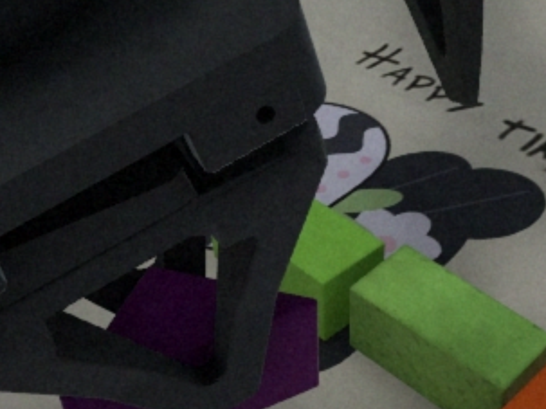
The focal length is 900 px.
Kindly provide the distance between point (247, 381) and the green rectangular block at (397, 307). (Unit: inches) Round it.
It comes to 4 inches.
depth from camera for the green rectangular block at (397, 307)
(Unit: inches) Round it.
About 11 inches from the camera.
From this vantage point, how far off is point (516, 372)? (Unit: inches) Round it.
I'd estimate 10 inches.
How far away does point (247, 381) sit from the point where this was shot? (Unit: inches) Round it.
Maybe 7 inches.
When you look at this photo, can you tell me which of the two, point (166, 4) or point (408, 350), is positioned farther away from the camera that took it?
Point (408, 350) is deeper.
